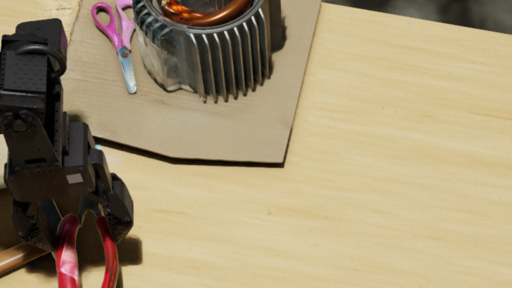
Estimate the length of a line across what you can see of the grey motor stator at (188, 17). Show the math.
Physical size ≈ 16.7 cm
Opposite edges: (133, 21), (280, 12)
Size in the image = √((280 − 133)² + (21 − 12)²) = 147 px
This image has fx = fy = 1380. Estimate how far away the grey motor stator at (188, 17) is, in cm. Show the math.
Depth = focal length × physical size / size in the image = 1380 × 16.7 / 147 = 156.8 cm
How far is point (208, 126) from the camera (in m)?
1.570
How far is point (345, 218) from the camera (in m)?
1.525
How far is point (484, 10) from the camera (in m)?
2.598
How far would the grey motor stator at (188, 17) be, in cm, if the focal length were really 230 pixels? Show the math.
Depth = focal length × physical size / size in the image = 230 × 16.7 / 147 = 26.1 cm
